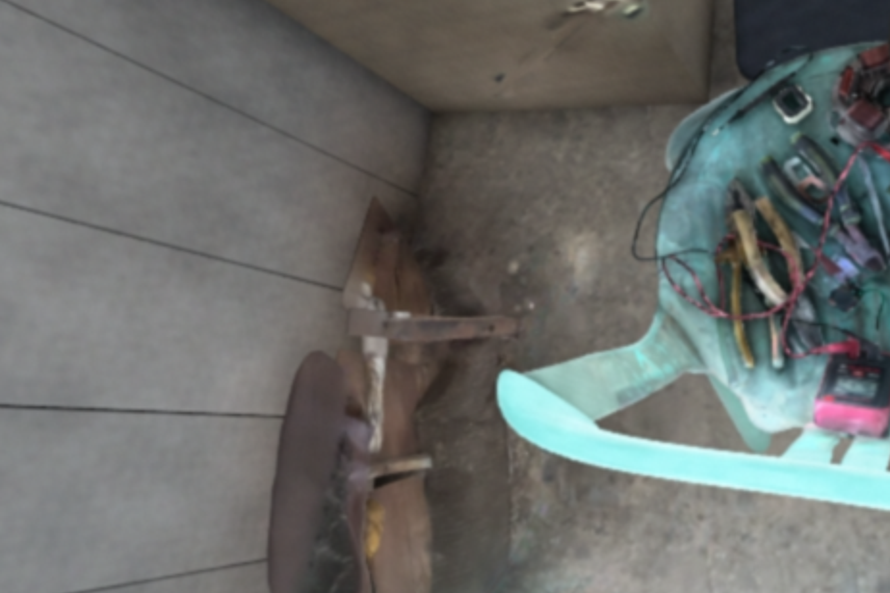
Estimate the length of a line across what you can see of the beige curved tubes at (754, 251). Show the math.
Actual span ~ 10.4 cm
Endpoints: (733, 213), (782, 302)
Apparent span = sqrt((782 - 733)**2 + (302 - 213)**2) = 102 px
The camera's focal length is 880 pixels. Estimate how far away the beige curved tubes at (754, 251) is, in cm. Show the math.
Distance = focal length * actual span / apparent span = 880 * 10.4 / 102 = 89.7 cm
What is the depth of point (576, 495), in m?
1.386
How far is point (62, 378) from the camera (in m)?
0.944
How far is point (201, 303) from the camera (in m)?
1.121
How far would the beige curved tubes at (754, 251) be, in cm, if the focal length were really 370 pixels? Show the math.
Distance = focal length * actual span / apparent span = 370 * 10.4 / 102 = 37.7 cm
